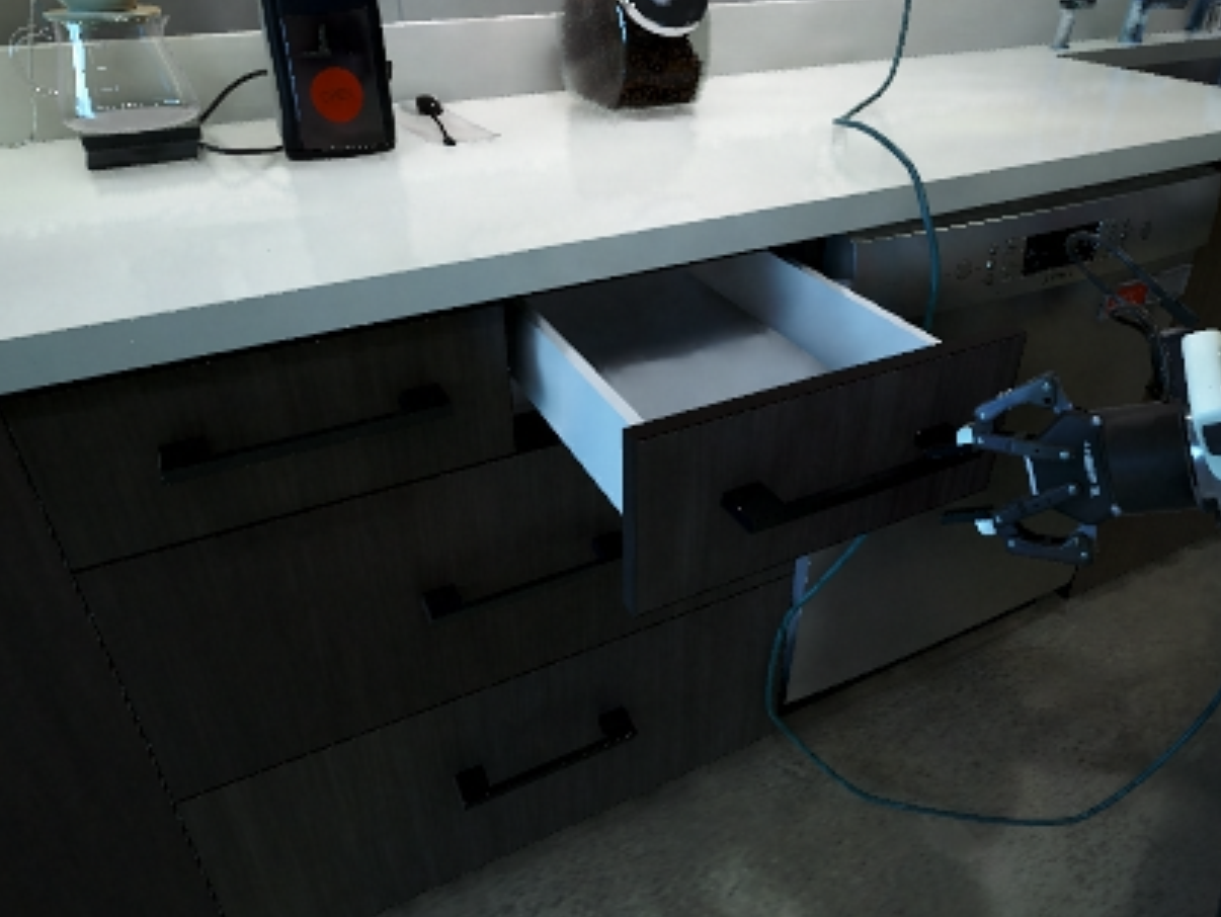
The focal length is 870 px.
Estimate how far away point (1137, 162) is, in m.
1.050
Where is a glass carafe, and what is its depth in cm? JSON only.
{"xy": [104, 62], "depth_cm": 90.8}
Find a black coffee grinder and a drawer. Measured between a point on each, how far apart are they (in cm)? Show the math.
Black coffee grinder: at (314, 122), depth ≈ 93.5 cm
Drawer: at (605, 721), depth ≈ 108.5 cm
Difference across the image ≈ 75.6 cm
Depth difference = 108.5 - 93.5 = 15.0 cm
Straight-line distance = sqrt(difference across the image^2 + depth difference^2) = sqrt(75.6^2 + 15.0^2) = 77.1 cm
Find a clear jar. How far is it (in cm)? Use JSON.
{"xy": [612, 68], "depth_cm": 111.8}
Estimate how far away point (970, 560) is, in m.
1.295
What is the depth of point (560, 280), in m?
0.763
